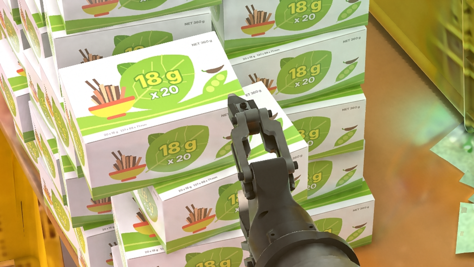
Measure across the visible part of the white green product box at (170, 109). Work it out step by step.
Physical size: about 15.0 cm
Opposite edges: (70, 136), (243, 90)
Size in pixels = sqrt((243 - 70)^2 + (136 - 90)^2) = 179 px
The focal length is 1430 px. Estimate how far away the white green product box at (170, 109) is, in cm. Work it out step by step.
Depth = focal length * physical size / size in pixels = 1430 * 15.0 / 179 = 119.8 cm
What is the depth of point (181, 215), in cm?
122.2
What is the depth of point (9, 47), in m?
1.543
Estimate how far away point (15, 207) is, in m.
2.133
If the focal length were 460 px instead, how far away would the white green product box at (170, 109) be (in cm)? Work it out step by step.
Depth = focal length * physical size / size in pixels = 460 * 15.0 / 179 = 38.5 cm
